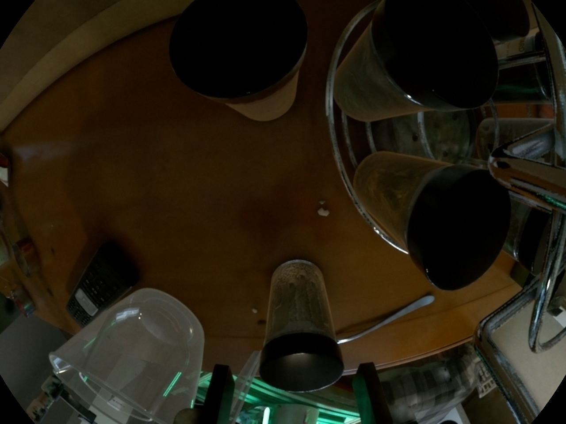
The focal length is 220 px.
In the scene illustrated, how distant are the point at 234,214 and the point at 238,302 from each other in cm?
8.4

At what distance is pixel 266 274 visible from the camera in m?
0.181

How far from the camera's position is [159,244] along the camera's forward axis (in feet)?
0.577

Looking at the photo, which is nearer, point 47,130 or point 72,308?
point 47,130

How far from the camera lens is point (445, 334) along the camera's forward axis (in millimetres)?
210

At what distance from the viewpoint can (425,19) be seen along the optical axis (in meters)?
0.037

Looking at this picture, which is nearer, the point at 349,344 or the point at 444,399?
the point at 349,344

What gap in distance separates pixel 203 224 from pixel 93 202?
12.5 centimetres

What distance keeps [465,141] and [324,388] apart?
55.6 cm

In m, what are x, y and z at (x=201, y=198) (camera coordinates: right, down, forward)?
(-0.062, -0.010, 0.162)

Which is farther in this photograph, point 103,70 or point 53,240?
point 53,240

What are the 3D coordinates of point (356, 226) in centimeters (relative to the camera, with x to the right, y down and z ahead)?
(5.6, 1.1, 16.6)

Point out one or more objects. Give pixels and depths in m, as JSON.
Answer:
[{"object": "spice jar", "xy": [435, 57], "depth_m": 0.040}, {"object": "black remote control", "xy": [113, 274], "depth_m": 0.161}]

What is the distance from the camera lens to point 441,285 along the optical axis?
0.062 metres

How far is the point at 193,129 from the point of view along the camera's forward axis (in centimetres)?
14.7

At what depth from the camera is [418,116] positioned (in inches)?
3.91

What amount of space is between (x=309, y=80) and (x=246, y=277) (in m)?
0.161

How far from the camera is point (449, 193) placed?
0.052 meters
